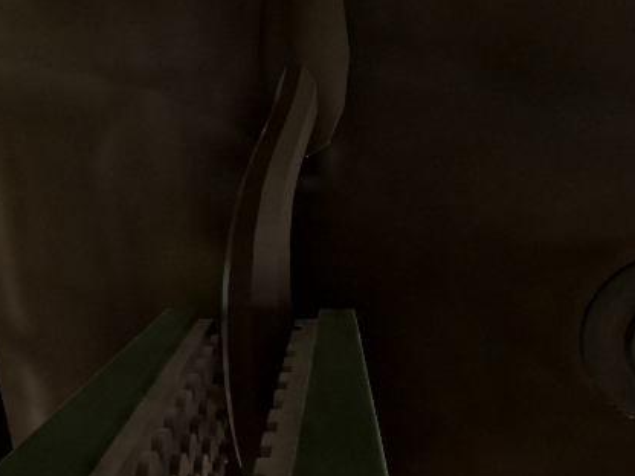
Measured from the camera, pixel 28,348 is 5.0 inches away.
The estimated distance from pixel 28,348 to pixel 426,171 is 3.5 inches.
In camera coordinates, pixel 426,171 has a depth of 3.4 inches.
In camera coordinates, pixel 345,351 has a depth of 2.7 inches.
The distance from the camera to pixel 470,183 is 3.3 inches.
